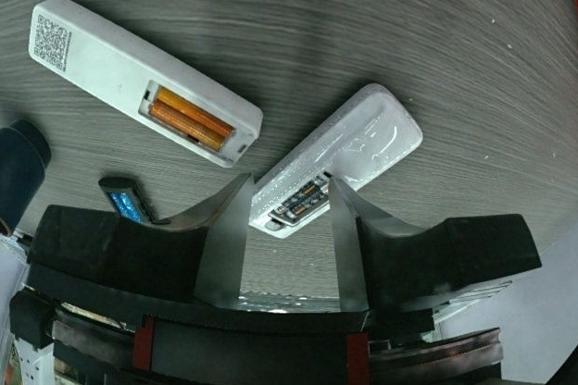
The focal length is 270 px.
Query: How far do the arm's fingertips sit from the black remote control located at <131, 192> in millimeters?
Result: 130 millimetres.
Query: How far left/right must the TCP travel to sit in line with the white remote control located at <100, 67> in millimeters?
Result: Left: 93 millimetres.
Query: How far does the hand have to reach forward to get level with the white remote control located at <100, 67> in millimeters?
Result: 16 millimetres.
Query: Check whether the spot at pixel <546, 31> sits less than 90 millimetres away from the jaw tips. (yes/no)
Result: No.
